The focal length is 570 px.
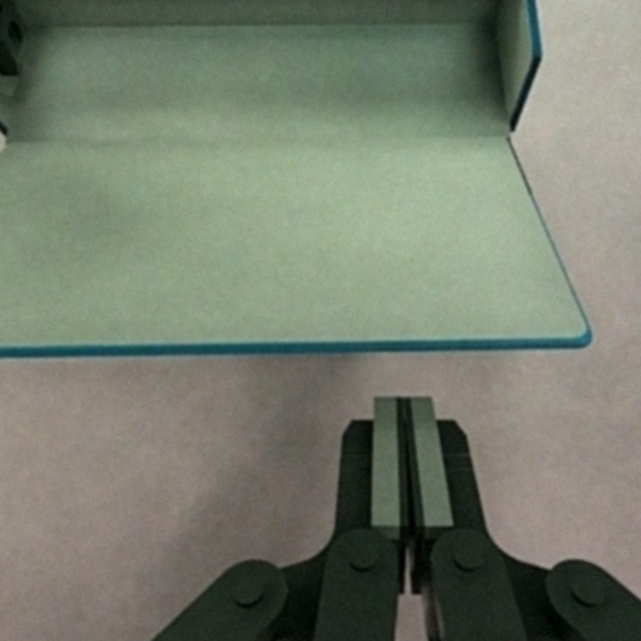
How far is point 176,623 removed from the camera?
0.291 feet

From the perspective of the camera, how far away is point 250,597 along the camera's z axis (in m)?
0.089

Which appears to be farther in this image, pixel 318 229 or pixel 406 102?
pixel 406 102

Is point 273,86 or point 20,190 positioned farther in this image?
point 273,86

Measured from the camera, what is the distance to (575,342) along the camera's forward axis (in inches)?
4.29

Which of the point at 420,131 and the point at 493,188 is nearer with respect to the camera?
the point at 493,188

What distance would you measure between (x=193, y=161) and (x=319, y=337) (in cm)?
8.4

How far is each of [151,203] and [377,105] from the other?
0.077 metres

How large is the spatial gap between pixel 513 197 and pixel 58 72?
152 mm

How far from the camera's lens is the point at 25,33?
0.563 feet

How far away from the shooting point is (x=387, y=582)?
0.298 feet

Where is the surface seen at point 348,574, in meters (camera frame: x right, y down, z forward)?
(0.005, 0.041, 0.093)

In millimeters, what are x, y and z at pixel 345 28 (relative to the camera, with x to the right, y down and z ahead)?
(9, -100, 192)

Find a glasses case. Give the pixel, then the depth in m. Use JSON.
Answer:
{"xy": [355, 188], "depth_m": 0.155}

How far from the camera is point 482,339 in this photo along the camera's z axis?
0.363ft

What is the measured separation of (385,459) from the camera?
0.114 m

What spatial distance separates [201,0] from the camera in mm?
187

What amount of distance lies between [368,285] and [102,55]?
13.4cm
